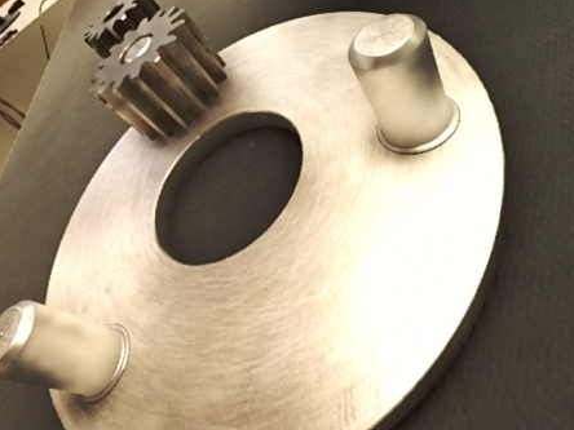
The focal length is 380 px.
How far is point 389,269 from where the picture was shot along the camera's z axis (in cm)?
7.4

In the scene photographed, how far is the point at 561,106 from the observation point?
80 mm

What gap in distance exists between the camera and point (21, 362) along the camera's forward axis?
0.075 meters

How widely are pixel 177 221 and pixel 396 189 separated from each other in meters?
0.071

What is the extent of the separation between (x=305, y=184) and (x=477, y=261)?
4.0 centimetres

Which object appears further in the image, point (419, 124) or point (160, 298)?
point (160, 298)

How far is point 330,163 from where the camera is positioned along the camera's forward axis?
92 millimetres

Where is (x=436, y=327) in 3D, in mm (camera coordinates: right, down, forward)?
(23, 17, 66)

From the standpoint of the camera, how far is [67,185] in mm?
170

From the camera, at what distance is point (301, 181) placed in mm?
93

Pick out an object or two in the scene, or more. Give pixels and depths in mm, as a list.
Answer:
- silver carrier [422, 221]: 75 mm
- silver gear [167, 85]: 121 mm

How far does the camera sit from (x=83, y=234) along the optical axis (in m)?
0.129

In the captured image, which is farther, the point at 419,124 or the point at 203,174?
the point at 203,174

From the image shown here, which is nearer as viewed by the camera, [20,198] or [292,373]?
[292,373]

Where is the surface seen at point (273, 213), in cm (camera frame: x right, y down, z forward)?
(-0.4, -0.2, 10.4)

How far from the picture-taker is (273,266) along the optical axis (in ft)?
0.282

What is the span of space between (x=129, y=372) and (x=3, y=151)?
1398 millimetres

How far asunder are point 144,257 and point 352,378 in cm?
6.6
